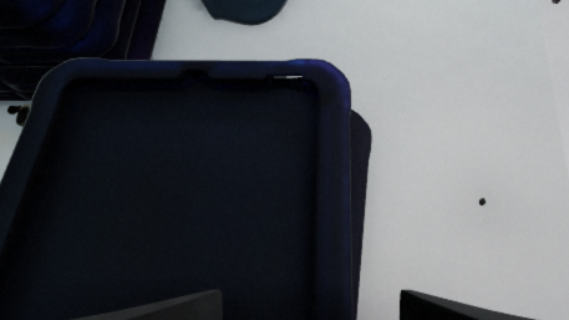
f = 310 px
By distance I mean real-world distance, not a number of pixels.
The vector from the point at (151, 247) to the point at (267, 217) has a length of 4.9 cm.
The range from the camera to the point at (151, 247) is 13.8 cm.
The depth of the point at (8, 92) exceeds that of the point at (289, 118) by 8.4 cm.
The distance from the point at (306, 267) to the point at (289, 118) is 6.9 cm.
distance from the point at (362, 163) to the point at (67, 308) is roughly 14.1 cm
